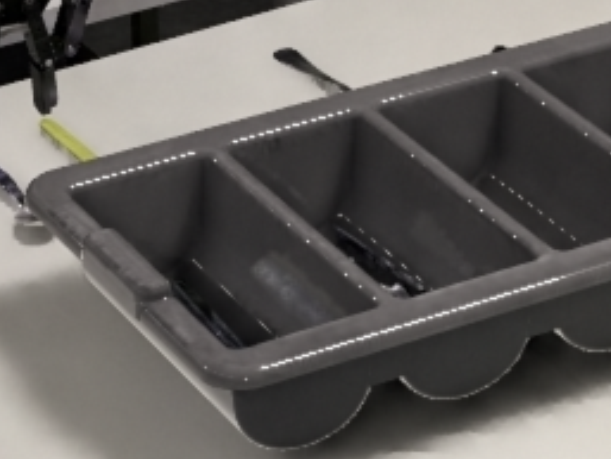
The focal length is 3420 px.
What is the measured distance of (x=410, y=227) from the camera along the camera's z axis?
2450 millimetres

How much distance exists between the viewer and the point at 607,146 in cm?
243.6

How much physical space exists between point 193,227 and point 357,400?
25.1 centimetres

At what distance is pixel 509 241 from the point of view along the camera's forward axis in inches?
91.68

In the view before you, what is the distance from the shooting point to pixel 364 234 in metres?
2.49

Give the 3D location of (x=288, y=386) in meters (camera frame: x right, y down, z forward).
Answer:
(-0.011, 0.103, 2.237)

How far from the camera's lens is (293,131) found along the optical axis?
247.5 cm

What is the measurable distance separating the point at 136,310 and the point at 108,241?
0.235 feet

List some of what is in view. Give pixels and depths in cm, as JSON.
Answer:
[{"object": "grey utensil organizer", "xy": [426, 172], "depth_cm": 241.6}]

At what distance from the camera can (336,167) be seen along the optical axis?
250.5 cm

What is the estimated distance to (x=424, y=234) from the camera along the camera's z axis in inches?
95.82

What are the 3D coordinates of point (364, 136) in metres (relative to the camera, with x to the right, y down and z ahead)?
(0.043, -0.067, 2.488)

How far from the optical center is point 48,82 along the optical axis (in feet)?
8.39
